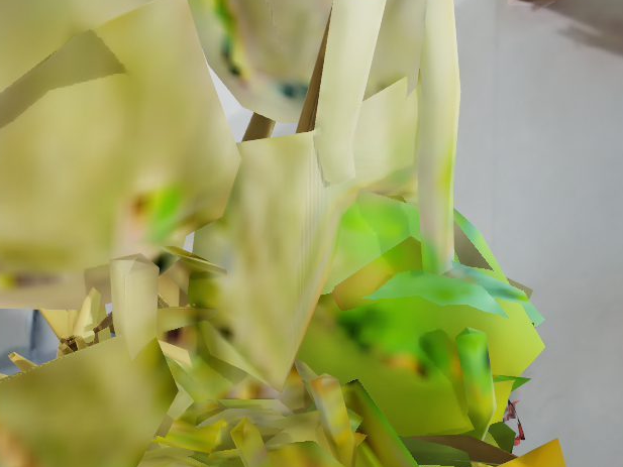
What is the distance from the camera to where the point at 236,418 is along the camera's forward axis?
0.064 m

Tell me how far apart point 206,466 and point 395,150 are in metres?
0.057

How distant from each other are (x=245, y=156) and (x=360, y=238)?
2.6 centimetres

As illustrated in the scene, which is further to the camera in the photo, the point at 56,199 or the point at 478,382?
the point at 478,382

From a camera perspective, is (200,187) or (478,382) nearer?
(200,187)

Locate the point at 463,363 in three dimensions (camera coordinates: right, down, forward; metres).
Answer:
(0.023, 0.020, 0.072)

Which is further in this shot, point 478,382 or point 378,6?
point 478,382

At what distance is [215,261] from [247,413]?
0.024 meters

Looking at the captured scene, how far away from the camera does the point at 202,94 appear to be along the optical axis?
0.045 m

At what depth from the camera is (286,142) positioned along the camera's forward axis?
1.98 inches

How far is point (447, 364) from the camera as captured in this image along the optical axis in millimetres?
75

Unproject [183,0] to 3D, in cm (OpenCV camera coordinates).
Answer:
(-1.2, -2.2, 4.4)

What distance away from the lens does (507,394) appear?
2.98 inches

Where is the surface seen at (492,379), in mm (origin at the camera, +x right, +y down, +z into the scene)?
(28, 23, 73)

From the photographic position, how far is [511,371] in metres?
0.075

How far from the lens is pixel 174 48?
43 millimetres

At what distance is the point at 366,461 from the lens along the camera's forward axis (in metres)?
0.071

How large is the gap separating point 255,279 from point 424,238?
2.6cm

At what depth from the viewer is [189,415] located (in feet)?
0.205

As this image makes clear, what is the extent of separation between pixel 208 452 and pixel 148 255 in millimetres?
33

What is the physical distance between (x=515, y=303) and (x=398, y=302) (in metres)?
0.018
